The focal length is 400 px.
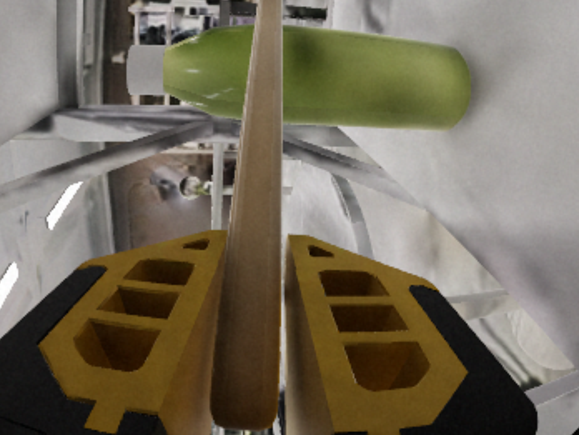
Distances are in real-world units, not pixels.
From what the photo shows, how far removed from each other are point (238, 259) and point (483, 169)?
0.690 ft

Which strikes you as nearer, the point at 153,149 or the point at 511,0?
the point at 511,0

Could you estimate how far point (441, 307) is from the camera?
63 mm

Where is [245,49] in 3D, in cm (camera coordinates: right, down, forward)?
(-2.4, -9.3, 20.8)

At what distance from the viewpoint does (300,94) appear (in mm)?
220

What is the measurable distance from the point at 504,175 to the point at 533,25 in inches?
3.49

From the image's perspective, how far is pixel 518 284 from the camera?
0.671 ft

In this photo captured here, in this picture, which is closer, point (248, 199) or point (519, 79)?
point (248, 199)

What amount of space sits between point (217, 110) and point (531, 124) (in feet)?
0.599

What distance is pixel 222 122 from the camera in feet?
1.868

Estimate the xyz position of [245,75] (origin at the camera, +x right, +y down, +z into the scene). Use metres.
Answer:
(-0.024, -0.078, 0.211)

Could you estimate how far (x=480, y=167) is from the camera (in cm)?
24.0

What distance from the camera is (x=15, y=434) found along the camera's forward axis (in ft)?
0.097

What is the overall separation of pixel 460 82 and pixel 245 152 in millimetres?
194

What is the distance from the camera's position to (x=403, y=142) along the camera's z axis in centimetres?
34.7

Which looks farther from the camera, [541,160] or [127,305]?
[541,160]

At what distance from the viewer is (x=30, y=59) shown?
39.8cm

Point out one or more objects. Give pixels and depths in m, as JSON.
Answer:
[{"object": "light wooden clothes hanger", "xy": [253, 340], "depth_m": 0.069}, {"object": "green drink bottle", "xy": [356, 85], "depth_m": 0.223}]
